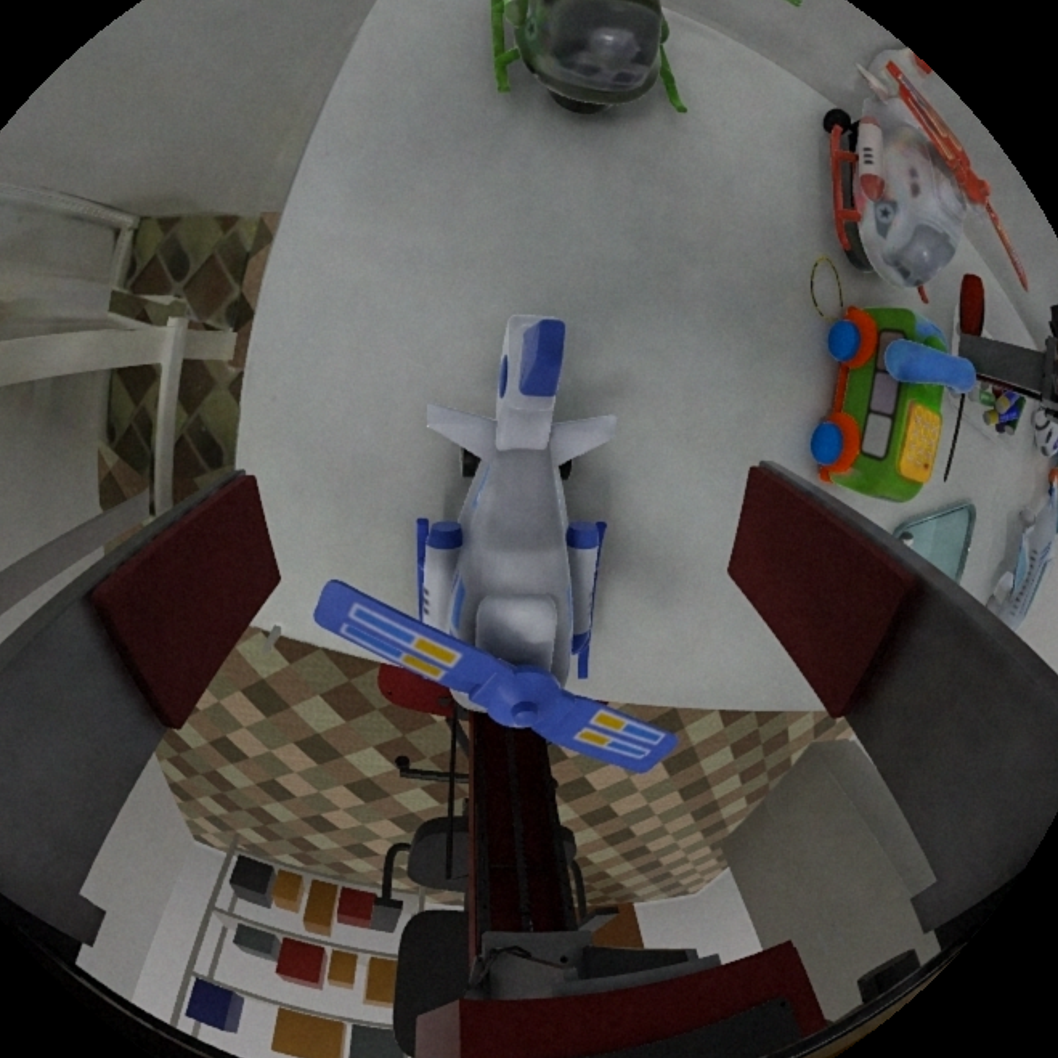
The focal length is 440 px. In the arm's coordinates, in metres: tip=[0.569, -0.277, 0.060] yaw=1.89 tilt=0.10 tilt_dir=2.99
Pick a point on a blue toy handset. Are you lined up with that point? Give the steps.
Blue toy handset: at (901, 363)
Where the gripper would land: (489, 440)
Error right in the image ≈ 0.207 m
Error up in the image ≈ 0.050 m
Image right, in the arm's axes = (cos(yaw), sin(yaw)) = (cos(1.89), sin(1.89)) = (-0.314, 0.949)
Image up, in the arm's axes = (-sin(yaw), cos(yaw)) = (-0.949, -0.314)
Move = error right × image right + error up × image up = 0.207 × (-0.314, 0.949) + 0.050 × (-0.949, -0.314) = (-0.112, 0.181) m
Target = tip + move = (0.569, -0.277) + (-0.112, 0.181) = (0.457, -0.096) m
Distance to move = √((-0.112)² + 0.181²) = 0.213 m
Lined up (within 0.02 m)? 0.213 ≥ 0.02, so no
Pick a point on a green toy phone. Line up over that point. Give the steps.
Green toy phone: at (875, 408)
Where the gripper would land: (489, 440)
Error right in the image ≈ 0.219 m
Error up in the image ≈ 0.023 m
Image right, in the arm's axes = (cos(yaw), sin(yaw)) = (cos(1.89), sin(1.89)) = (-0.314, 0.949)
Image up, in the arm's axes = (-sin(yaw), cos(yaw)) = (-0.949, -0.314)
Move = error right × image right + error up × image up = 0.219 × (-0.314, 0.949) + 0.023 × (-0.949, -0.314) = (-0.091, 0.201) m
Target = tip + move = (0.569, -0.277) + (-0.091, 0.201) = (0.478, -0.076) m
Distance to move = √((-0.091)² + 0.201²) = 0.221 m
Lined up before the move (within 0.02 m)? 0.221 ≥ 0.02, so no
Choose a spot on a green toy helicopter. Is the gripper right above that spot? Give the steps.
Green toy helicopter: at (565, 52)
Where the gripper would land: (489, 440)
Error right in the image ≈ 0.035 m
Error up in the image ≈ 0.174 m
Image right, in the arm's axes = (cos(yaw), sin(yaw)) = (cos(1.89), sin(1.89)) = (-0.314, 0.949)
Image up, in the arm's axes = (-sin(yaw), cos(yaw)) = (-0.949, -0.314)
Move = error right × image right + error up × image up = 0.035 × (-0.314, 0.949) + 0.174 × (-0.949, -0.314) = (-0.176, -0.021) m
Target = tip + move = (0.569, -0.277) + (-0.176, -0.021) = (0.393, -0.298) m
Distance to move = √((-0.176)² + (-0.021)²) = 0.177 m
Lined up (within 0.02 m)? 0.177 ≥ 0.02, so no
